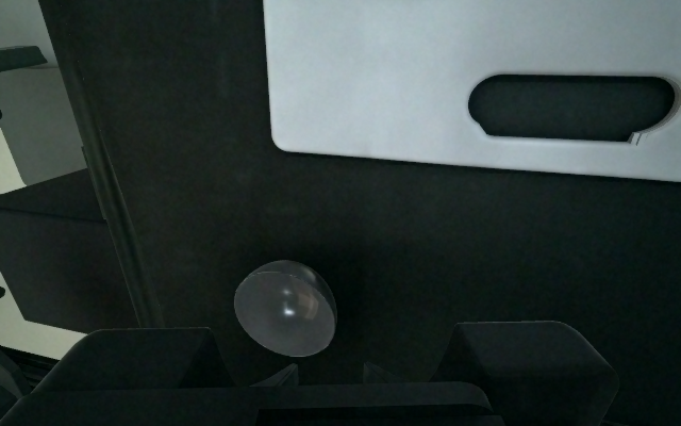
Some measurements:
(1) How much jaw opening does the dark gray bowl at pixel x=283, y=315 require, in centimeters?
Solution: 6.4 cm.
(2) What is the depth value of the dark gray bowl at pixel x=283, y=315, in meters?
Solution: 0.220 m.
